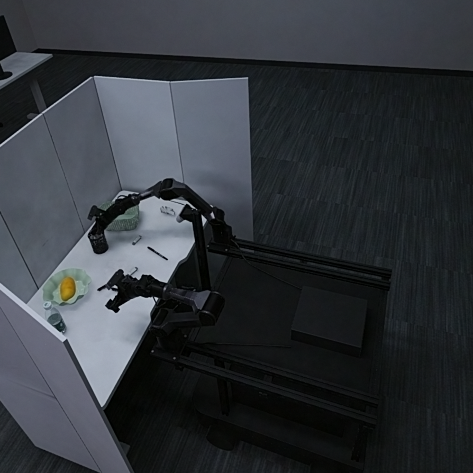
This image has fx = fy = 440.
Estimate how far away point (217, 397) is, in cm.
214.4
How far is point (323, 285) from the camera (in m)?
1.926
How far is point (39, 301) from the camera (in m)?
2.008
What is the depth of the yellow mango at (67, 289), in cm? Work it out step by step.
Actual size ~ 11.0 cm
Opposite edges: (67, 277), (67, 300)
Size in the image = 300 - 277 = 23 px
Depth = focal length * actual size / size in the image = 440 * 11.0 / 23 = 210.4 cm
